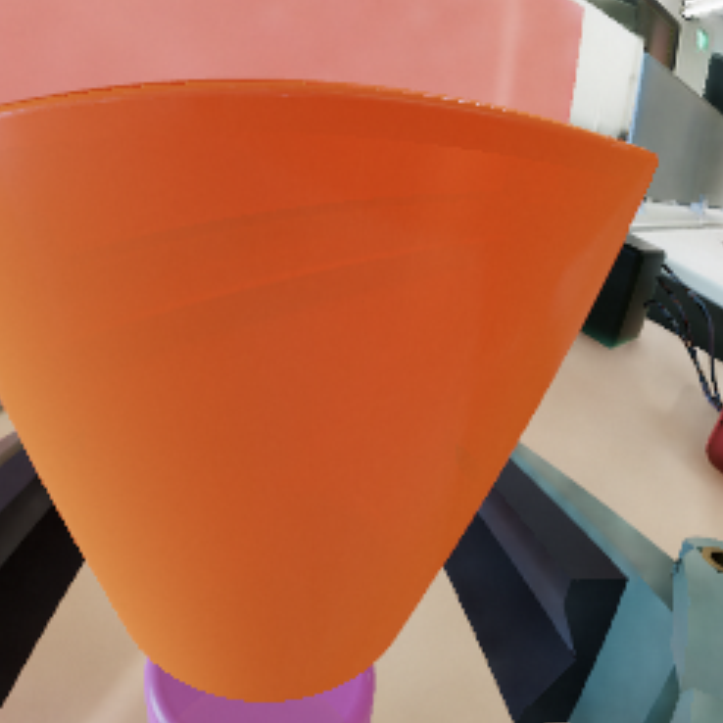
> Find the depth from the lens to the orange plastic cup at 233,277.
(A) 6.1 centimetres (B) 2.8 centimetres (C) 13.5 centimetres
B
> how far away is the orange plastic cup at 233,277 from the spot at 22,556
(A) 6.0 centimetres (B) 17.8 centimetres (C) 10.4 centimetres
A
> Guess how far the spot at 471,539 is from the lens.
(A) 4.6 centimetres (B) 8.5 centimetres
B
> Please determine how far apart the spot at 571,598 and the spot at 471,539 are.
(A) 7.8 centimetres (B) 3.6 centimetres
B
